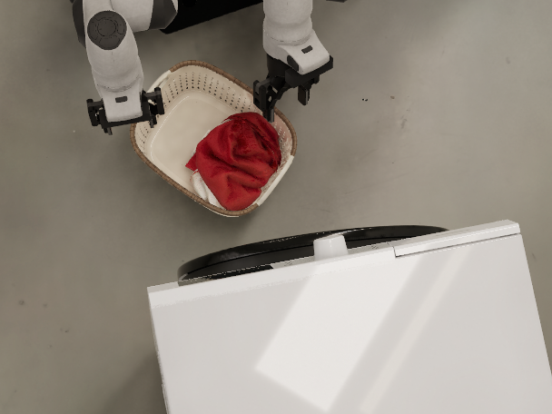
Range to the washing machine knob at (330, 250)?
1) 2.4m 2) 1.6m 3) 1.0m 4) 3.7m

4

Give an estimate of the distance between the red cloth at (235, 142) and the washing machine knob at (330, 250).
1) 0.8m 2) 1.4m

1

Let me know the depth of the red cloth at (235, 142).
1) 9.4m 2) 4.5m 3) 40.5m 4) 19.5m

2

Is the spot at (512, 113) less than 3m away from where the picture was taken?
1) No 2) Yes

1

